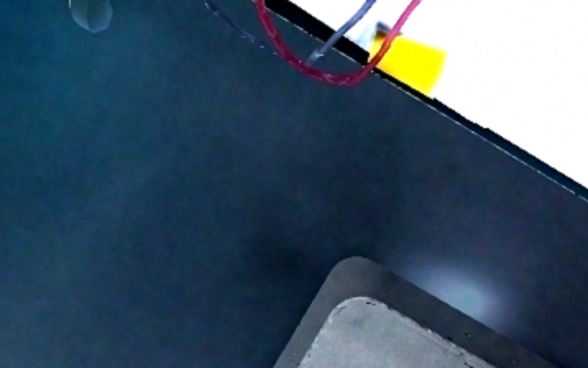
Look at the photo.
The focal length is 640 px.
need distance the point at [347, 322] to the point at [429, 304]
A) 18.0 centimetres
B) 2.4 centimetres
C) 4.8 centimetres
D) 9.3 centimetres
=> A) 18.0 centimetres
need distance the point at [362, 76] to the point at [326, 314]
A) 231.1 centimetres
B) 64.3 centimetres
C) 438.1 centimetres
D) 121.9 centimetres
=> B) 64.3 centimetres
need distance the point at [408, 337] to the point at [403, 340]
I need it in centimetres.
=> 0.8 centimetres
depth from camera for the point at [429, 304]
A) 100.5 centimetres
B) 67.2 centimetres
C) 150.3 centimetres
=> A) 100.5 centimetres
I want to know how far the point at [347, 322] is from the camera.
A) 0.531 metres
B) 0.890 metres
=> B) 0.890 metres
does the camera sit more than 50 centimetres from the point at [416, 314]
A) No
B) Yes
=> B) Yes
